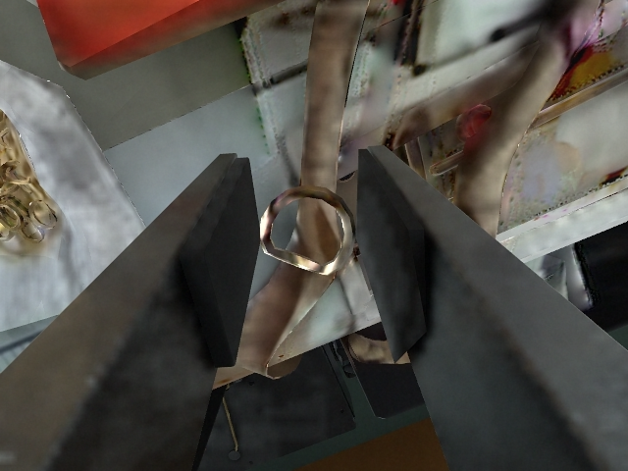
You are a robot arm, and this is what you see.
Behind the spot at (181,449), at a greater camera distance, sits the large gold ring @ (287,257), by 4.8 cm.
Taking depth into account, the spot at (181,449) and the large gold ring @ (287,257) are 5.2 cm apart.
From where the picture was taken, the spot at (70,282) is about 11.7 cm away.
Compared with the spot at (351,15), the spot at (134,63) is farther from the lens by 3.3 cm.
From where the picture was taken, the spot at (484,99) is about 12.1 cm away.
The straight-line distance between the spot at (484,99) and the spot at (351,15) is 6.9 cm.
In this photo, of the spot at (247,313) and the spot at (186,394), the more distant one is the spot at (247,313).
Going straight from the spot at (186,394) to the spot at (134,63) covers 12.6 cm.
